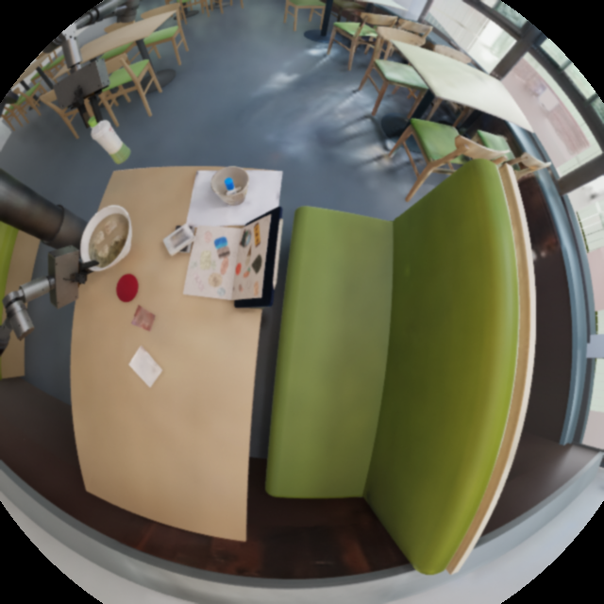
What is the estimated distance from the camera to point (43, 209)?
0.45 meters

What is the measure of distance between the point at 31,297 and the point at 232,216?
0.62 metres

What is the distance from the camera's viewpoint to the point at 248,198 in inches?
28.99

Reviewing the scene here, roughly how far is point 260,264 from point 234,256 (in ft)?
0.48

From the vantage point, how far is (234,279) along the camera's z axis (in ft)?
2.28

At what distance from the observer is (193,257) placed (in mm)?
699

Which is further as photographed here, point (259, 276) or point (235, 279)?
point (235, 279)

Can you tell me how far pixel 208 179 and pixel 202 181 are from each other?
0.02 meters

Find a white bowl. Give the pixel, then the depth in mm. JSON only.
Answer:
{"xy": [87, 243], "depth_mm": 561}

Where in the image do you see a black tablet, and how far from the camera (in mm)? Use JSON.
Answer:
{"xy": [276, 213], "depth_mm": 601}

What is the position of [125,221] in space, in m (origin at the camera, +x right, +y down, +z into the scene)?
(-0.522, -0.239, 0.584)

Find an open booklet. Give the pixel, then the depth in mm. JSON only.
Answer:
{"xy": [240, 267], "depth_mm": 681}

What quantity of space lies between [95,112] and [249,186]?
1.788ft

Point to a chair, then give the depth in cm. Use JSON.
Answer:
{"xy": [434, 141], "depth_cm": 118.8}

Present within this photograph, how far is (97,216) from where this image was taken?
562 mm

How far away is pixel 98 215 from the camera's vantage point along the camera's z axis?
1.845 ft

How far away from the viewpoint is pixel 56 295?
41.7 cm

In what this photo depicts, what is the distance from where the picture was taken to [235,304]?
26.92 inches

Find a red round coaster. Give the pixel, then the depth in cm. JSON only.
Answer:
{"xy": [124, 292], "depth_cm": 66.5}

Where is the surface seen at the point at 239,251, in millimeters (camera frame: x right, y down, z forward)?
(-183, -147, 701)

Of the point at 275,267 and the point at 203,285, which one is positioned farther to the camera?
the point at 203,285

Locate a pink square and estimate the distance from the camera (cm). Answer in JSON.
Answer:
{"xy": [139, 319], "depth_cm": 66.3}

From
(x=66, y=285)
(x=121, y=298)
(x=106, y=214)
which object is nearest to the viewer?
(x=66, y=285)
